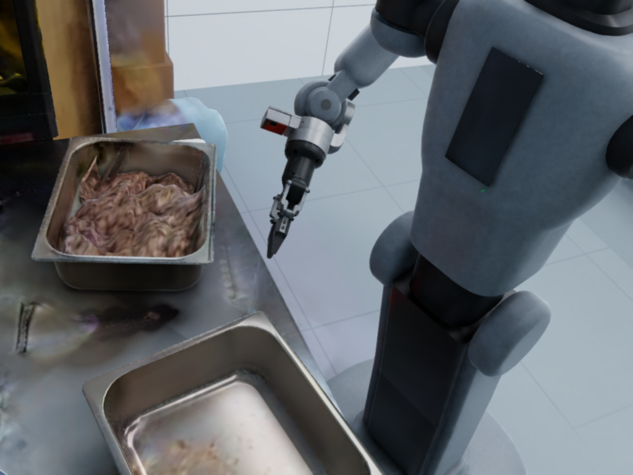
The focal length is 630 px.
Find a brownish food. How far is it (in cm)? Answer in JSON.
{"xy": [126, 221], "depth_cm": 109.5}
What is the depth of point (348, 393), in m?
1.576
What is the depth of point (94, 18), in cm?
175.8
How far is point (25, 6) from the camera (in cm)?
111.3
